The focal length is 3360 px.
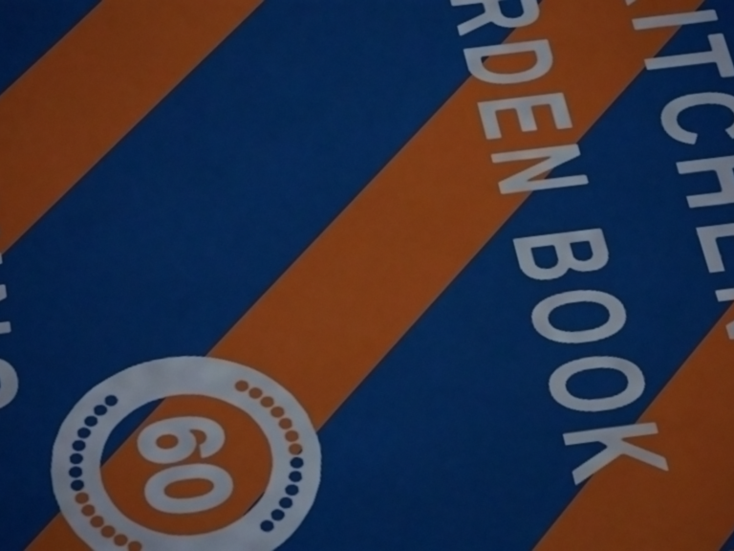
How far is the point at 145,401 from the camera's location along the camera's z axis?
1.583 feet

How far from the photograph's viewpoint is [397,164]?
0.51 meters

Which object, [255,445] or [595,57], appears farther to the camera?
[595,57]

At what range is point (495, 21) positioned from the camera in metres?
0.53

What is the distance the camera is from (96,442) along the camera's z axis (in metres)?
0.48

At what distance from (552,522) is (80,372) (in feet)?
0.24

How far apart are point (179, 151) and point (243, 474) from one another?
6.3 cm

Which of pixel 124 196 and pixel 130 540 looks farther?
pixel 124 196

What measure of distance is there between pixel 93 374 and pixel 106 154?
4.3 cm

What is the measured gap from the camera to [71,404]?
18.98 inches

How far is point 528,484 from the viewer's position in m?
0.47

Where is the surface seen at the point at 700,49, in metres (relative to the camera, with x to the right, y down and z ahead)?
(0.053, -0.036, 0.529)

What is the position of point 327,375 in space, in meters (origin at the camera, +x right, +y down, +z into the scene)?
(-0.006, 0.014, 0.486)

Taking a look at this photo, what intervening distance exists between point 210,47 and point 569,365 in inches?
3.31

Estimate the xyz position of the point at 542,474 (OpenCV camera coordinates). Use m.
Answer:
(0.025, 0.028, 0.475)

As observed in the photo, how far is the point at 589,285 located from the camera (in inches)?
19.58

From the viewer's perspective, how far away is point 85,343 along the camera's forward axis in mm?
489

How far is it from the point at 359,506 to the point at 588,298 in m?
0.05

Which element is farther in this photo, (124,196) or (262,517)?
(124,196)

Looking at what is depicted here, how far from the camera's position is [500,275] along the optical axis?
498 mm

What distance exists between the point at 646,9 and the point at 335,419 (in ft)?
0.32
